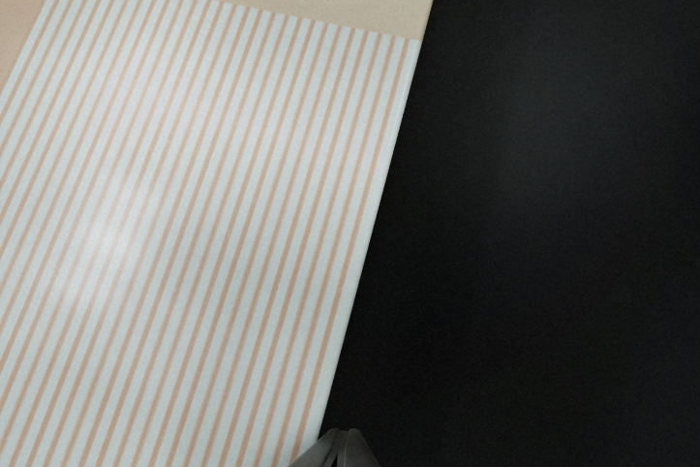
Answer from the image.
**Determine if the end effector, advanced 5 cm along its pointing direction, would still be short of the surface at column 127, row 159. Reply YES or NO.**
NO

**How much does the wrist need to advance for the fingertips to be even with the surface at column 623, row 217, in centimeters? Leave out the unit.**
6.2

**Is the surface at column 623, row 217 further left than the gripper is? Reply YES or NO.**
NO

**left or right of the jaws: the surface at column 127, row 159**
left

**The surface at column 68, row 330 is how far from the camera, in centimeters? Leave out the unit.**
9.4

